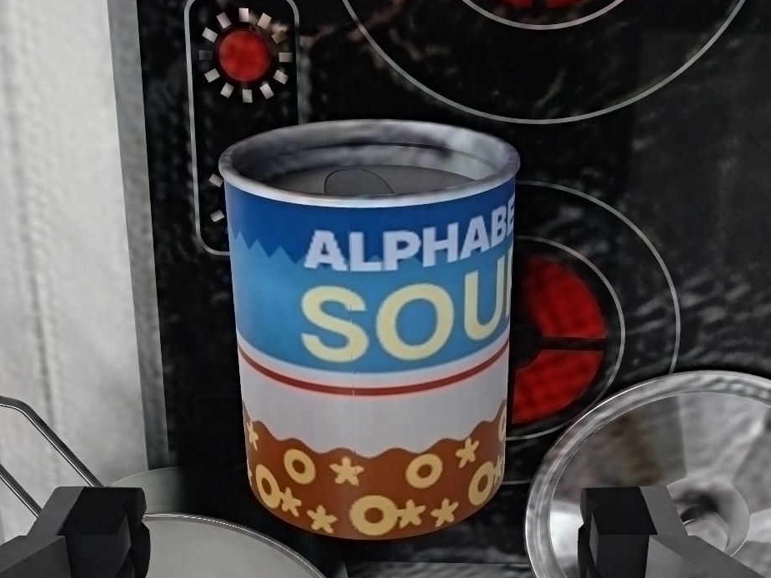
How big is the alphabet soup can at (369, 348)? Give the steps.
True size ≈ 10.2 cm
Edges: (369, 119), (369, 539)
Size in pixels = 539 - 119 = 420 px
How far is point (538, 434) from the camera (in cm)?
29.0
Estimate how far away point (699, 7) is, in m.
0.244
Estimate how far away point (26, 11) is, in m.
0.249
